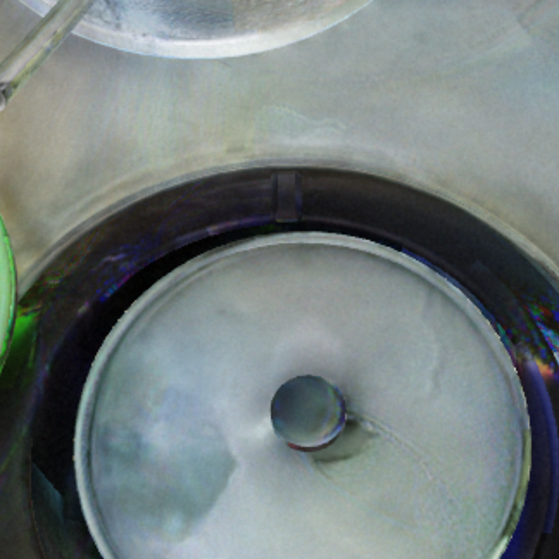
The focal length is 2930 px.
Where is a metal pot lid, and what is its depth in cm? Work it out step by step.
Pixel: (385, 440)
Edge pixels: (72, 449), (531, 449)
Span in pixels = 531 - 72 = 459 px
Actual span ≈ 25.0 cm
Distance from the camera = focal length · actual span / span in pixels = 2930 · 25.0 / 459 = 159.6 cm
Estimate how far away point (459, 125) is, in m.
1.781
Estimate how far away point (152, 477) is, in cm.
157.9
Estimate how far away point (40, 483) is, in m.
1.669
